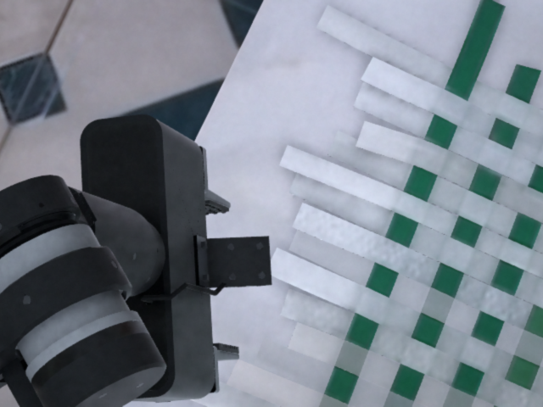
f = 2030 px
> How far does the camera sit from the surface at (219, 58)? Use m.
1.81 meters
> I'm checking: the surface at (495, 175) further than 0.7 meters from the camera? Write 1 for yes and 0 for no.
1
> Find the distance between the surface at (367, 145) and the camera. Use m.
1.31 meters
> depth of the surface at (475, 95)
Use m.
1.32 meters
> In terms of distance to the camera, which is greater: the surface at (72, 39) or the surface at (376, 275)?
the surface at (72, 39)
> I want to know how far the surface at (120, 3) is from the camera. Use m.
1.82 meters
